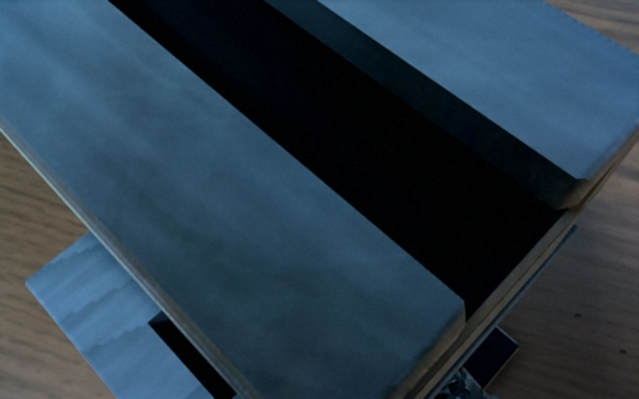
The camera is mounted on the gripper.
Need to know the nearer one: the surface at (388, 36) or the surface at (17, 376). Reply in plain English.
The nearer to the camera, of the surface at (388, 36) and the surface at (17, 376), is the surface at (388, 36).

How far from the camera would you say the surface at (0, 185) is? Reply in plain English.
Relative to the camera, the surface at (0, 185) sits at a depth of 19.4 cm.

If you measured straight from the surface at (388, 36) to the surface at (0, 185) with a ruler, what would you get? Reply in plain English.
Measured in 3D, the distance from the surface at (388, 36) to the surface at (0, 185) is 19.7 cm.

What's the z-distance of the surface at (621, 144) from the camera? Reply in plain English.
The distance from the camera to the surface at (621, 144) comes out to 2.6 cm.

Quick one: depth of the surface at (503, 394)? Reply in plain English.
The depth at the surface at (503, 394) is 16.1 cm.

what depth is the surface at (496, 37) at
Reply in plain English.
The photo places the surface at (496, 37) at a depth of 2.9 cm.

